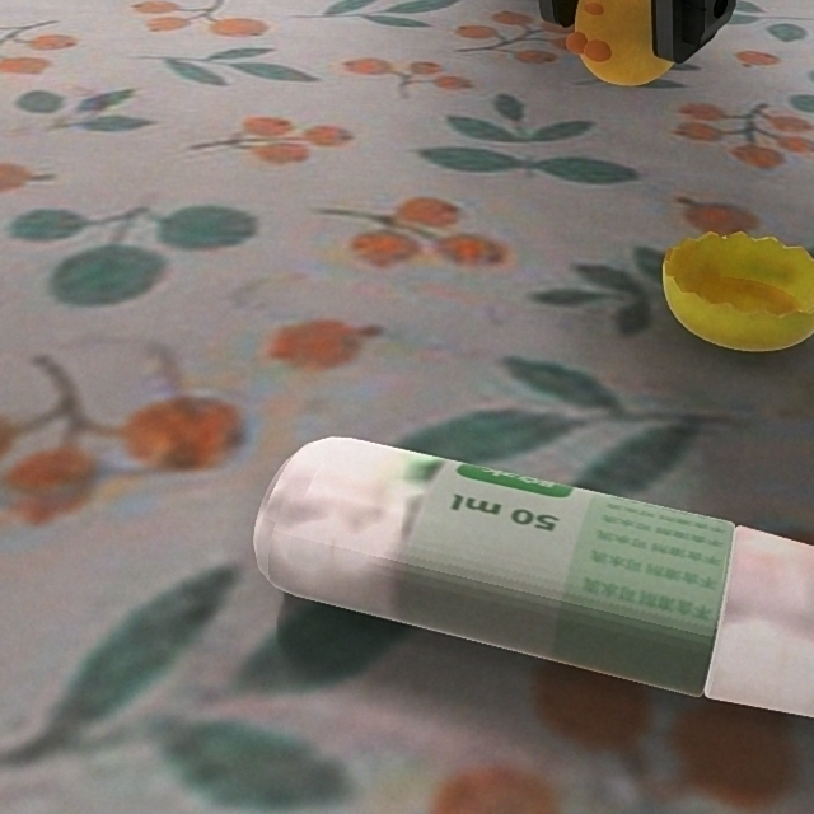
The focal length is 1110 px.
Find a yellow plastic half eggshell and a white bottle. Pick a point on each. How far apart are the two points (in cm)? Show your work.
Yellow plastic half eggshell: pixel (772, 290), depth ~ 32.4 cm
White bottle: pixel (608, 607), depth ~ 18.9 cm
Offset in the image plane ~ 9.2 cm
Depth offset = 32.4 - 18.9 = 13.5 cm
Distance = sqrt(offset in the image plane**2 + depth offset**2) = sqrt(9.2**2 + 13.5**2) = 16.3 cm
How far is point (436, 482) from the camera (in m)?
0.206
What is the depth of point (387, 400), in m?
0.278
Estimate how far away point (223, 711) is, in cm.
19.6
